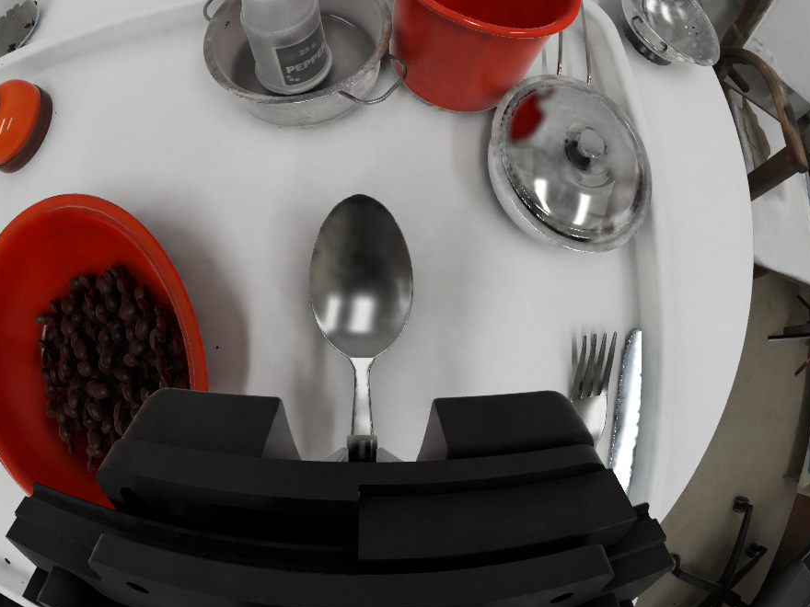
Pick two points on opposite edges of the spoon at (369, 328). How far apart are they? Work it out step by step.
Actual size ≈ 3.4 cm
Opposite edges: (318, 328), (404, 328)
Size in pixels = 404 - 318 = 86 px
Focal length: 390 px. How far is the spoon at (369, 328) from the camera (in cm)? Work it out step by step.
Depth = focal length × actual size / size in pixels = 390 × 3.4 / 86 = 15.4 cm
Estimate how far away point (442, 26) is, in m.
0.141
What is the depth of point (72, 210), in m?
0.144
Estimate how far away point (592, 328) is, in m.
0.193
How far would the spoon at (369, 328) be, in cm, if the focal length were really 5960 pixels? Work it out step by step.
Depth = focal length × actual size / size in pixels = 5960 × 3.4 / 86 = 235.6 cm
